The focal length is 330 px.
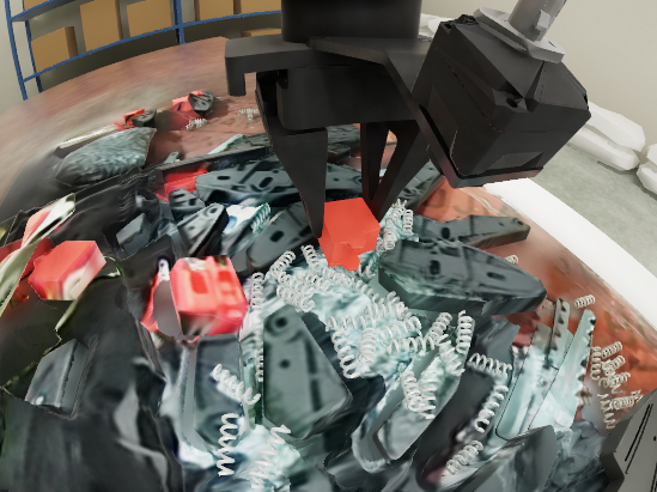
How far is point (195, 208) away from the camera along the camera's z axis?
0.698 feet

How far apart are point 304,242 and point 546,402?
0.507 feet

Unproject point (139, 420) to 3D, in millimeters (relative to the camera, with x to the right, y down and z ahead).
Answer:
(-75, 67, 102)

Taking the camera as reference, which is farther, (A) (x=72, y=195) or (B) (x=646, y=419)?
(A) (x=72, y=195)

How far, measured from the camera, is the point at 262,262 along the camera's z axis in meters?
0.17

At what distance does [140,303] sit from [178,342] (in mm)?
32

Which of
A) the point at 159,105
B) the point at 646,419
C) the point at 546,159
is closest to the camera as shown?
the point at 546,159

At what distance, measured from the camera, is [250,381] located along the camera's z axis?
0.414 ft

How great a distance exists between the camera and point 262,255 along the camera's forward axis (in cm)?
17.3

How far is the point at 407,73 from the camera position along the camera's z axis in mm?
67

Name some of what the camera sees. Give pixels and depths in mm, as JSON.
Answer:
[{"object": "red block", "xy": [353, 228], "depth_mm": 169}]

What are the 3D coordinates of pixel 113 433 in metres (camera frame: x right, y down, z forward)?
(-0.087, 0.072, 0.097)

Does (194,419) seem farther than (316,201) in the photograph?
No

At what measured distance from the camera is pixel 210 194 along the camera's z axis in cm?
21.5

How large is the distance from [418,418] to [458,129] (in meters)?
0.11

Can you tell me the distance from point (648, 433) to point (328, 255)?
0.18 meters

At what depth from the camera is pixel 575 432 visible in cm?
10.6

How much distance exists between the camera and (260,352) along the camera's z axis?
13.5 cm
